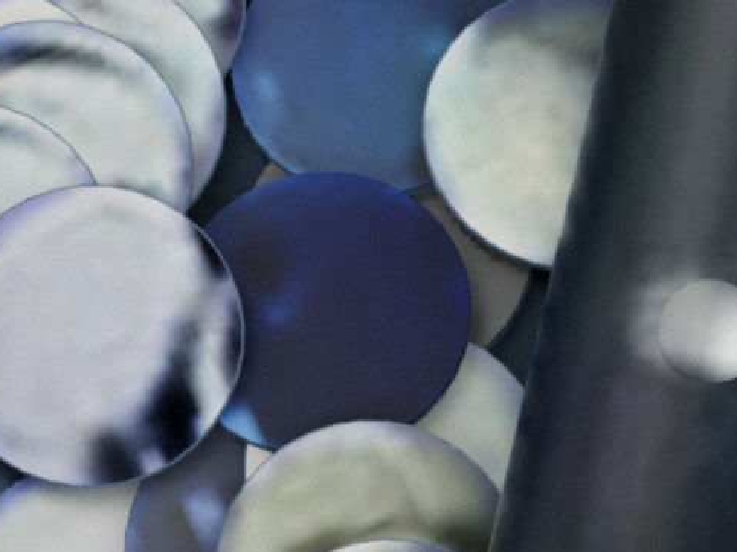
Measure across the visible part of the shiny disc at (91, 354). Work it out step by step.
Real size ~ 4.1 cm
Edges: (91, 184), (91, 487)
Apparent size = 487 - 184 = 303 px
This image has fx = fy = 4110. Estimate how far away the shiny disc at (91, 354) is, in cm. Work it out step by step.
Depth = focal length * real size / apparent size = 4110 * 4.1 / 303 = 55.6 cm
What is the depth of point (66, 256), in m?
0.558
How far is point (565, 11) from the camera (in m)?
0.576
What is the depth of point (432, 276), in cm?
56.3
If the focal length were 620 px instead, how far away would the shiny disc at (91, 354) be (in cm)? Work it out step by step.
Depth = focal length * real size / apparent size = 620 * 4.1 / 303 = 8.4 cm
